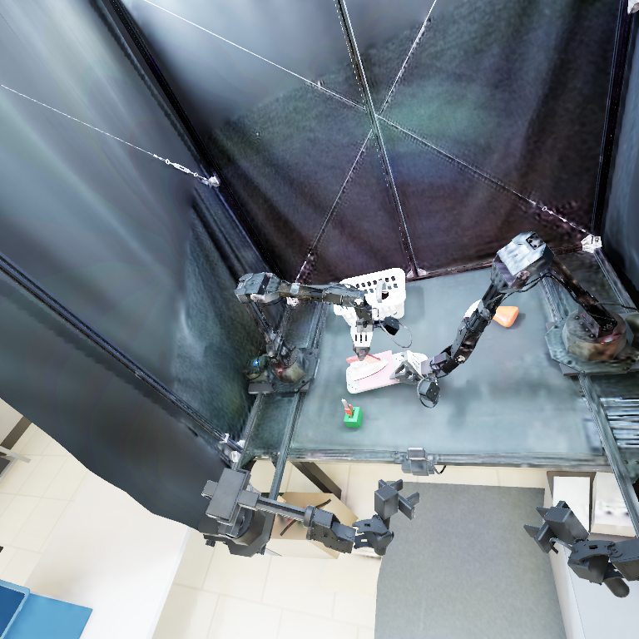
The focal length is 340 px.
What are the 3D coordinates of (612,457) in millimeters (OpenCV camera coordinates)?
(649, 305, 761)

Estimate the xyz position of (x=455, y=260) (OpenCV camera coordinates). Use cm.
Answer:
(53.4, -23.3, 135.0)

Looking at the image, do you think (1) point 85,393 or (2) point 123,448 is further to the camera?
(2) point 123,448

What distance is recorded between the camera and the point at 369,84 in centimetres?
97.6

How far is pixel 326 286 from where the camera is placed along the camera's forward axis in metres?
0.99

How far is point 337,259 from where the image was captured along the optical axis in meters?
1.45

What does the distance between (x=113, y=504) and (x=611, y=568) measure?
149.0 centimetres

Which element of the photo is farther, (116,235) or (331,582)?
(331,582)

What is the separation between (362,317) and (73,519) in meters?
1.37

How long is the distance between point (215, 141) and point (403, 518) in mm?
1702

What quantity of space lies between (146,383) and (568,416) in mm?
1077

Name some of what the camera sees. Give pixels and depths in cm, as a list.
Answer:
- pink rectangular sheet (385, 372): 111.5 cm

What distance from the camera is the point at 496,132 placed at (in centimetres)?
100.7

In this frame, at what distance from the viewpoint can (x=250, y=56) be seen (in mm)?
979

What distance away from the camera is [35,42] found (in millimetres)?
774

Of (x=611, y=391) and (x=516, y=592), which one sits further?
(x=516, y=592)

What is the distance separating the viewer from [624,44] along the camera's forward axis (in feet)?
2.63

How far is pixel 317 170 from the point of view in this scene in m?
1.19
